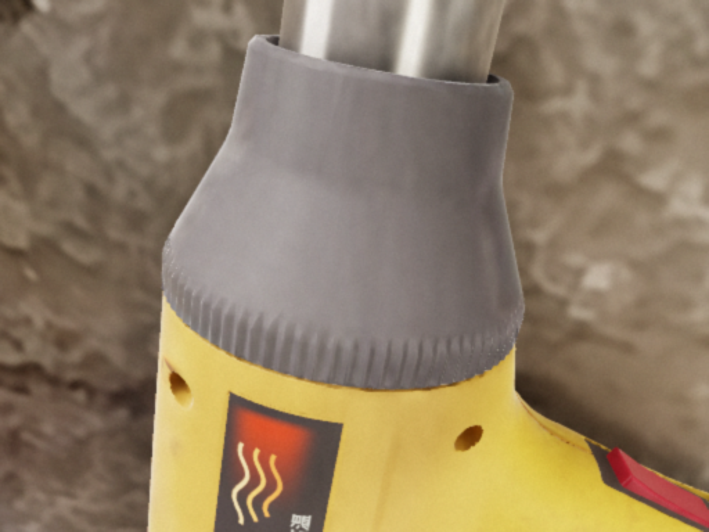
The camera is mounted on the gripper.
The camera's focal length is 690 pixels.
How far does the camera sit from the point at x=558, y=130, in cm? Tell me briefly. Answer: The camera is separated from the point at x=558, y=130 by 13.3cm.
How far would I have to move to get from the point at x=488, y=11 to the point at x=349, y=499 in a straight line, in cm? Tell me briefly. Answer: A string stretched from the point at x=488, y=11 to the point at x=349, y=499 would measure 6.9cm.
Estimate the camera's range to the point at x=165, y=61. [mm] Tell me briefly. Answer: Measured from the camera, the point at x=165, y=61 is 137mm away.
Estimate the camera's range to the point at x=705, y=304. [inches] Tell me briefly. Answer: The point at x=705, y=304 has a depth from the camera of 5.6in.
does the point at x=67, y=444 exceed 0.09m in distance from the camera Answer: yes
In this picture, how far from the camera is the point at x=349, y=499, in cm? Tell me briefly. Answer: The distance from the camera to the point at x=349, y=499 is 9.8cm.
